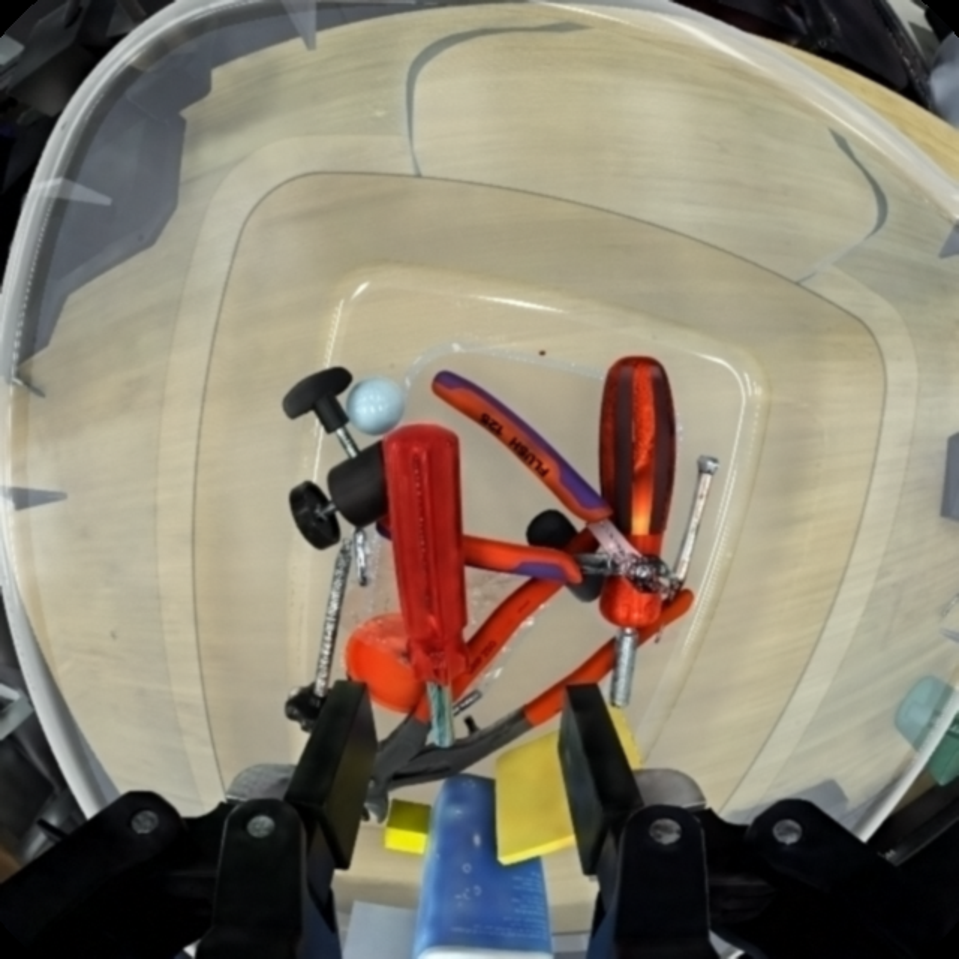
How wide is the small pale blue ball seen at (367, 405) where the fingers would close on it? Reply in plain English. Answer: That'd be about 23 mm.
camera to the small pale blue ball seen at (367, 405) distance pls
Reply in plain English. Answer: About 167 mm from the camera.
